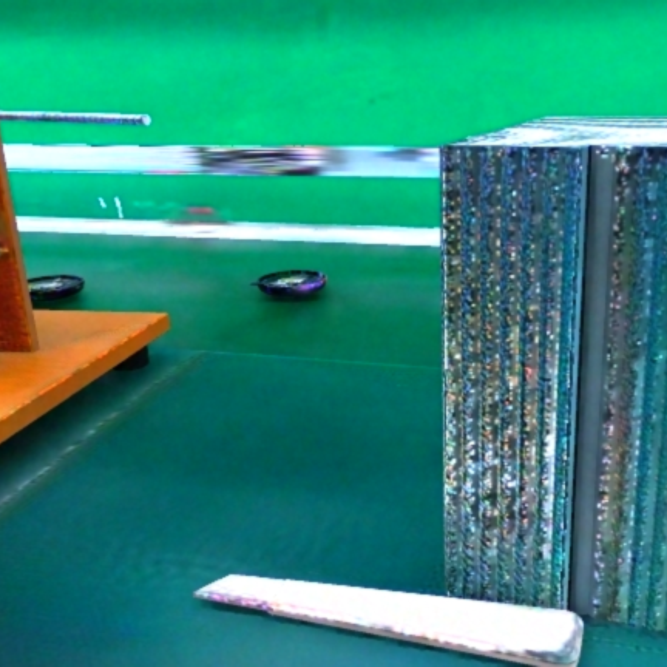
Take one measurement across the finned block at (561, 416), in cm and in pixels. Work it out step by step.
Actual span ≈ 12.4 cm
Opposite edges: (538, 606), (598, 116)
Span in pixels = √((598 - 538)² + (606 - 116)²) = 494 px
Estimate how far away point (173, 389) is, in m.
0.37
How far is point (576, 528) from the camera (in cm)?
20.7
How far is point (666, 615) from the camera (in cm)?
20.6
